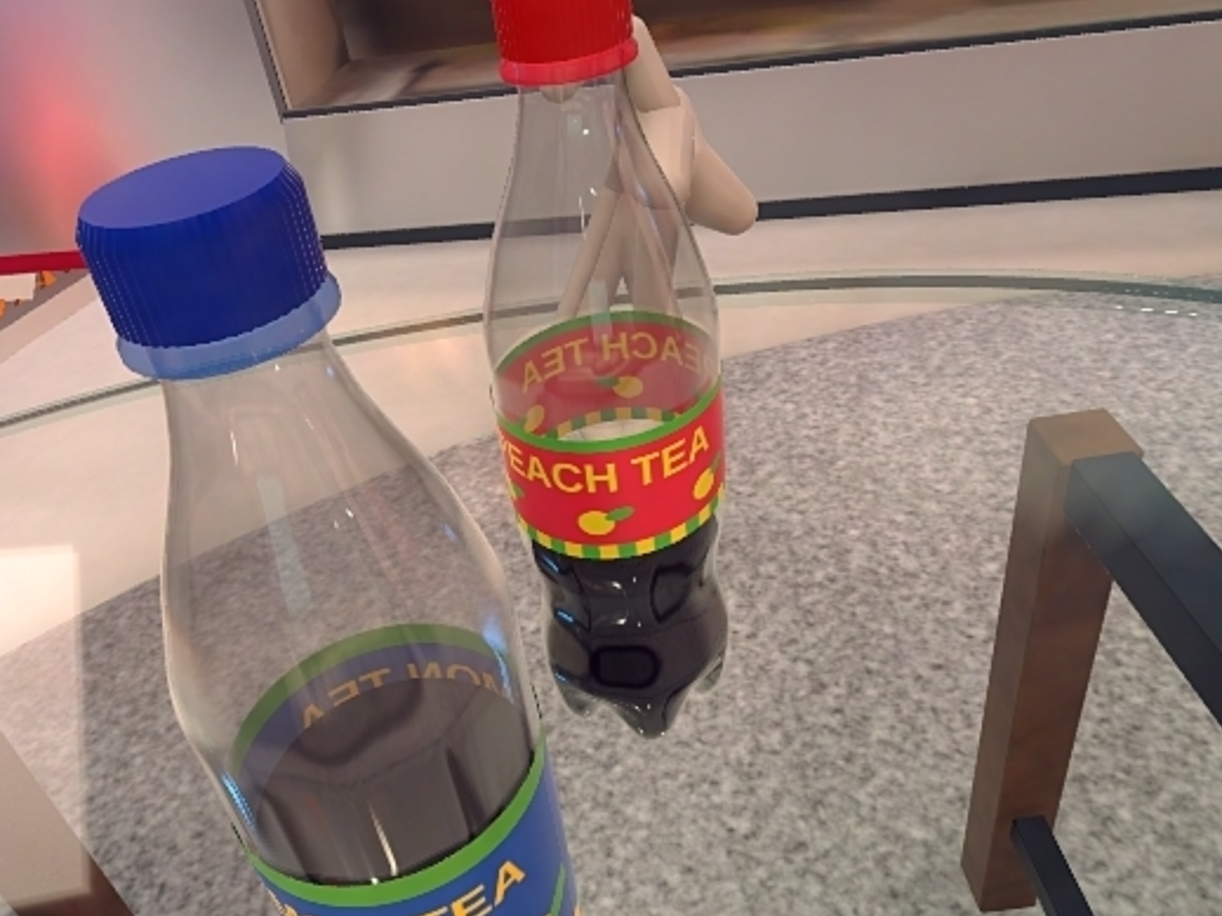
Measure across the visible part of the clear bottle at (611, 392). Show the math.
True size ≈ 6.0 cm
Endpoints: (492, 408), (722, 379)
Size in pixels = √((722 - 492)² + (408 - 379)²) = 232 px
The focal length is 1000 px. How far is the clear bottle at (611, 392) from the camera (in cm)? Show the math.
Distance from the camera = focal length × true size / size in pixels = 1000 × 6.0 / 232 = 25.9 cm
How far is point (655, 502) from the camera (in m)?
0.259
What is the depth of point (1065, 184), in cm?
141.9
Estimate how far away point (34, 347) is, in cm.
156.2
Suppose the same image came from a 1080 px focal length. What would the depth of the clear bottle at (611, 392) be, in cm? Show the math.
Distance from the camera = focal length × true size / size in pixels = 1080 × 6.0 / 232 = 27.9 cm
